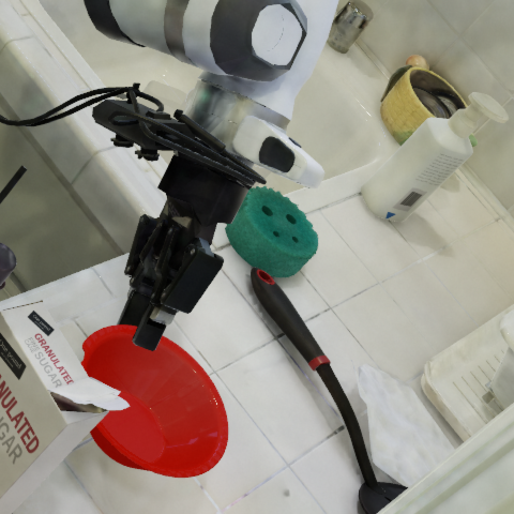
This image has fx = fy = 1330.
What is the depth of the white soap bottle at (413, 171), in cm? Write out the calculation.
Actual size ≈ 14.0 cm
Edge pixels: (372, 213), (453, 132)
Apparent size = √((453 − 372)² + (213 − 132)²) = 115 px
Distance = focal length × actual size ÷ apparent size = 1330 × 14.0 ÷ 115 = 161.9 cm
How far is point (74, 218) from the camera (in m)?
1.42
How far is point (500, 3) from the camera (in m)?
1.74
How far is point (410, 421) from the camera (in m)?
1.38
